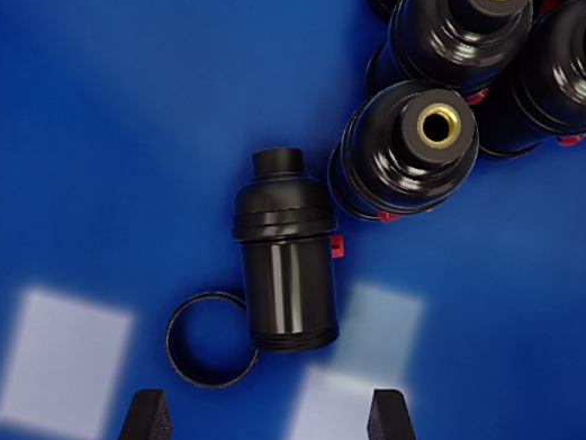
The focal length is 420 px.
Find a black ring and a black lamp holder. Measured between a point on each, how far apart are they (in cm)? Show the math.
Black ring: at (169, 341), depth ≈ 17.5 cm
Black lamp holder: at (447, 28), depth ≈ 11.8 cm
Difference in the image plane ≈ 13.6 cm
Depth difference = 17.5 − 11.8 = 5.7 cm
Total distance = √(difference in the image plane² + depth difference²) = √(13.6² + 5.7²) = 14.7 cm
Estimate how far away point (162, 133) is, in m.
0.180
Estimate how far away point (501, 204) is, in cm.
18.4
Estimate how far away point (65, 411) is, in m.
0.184
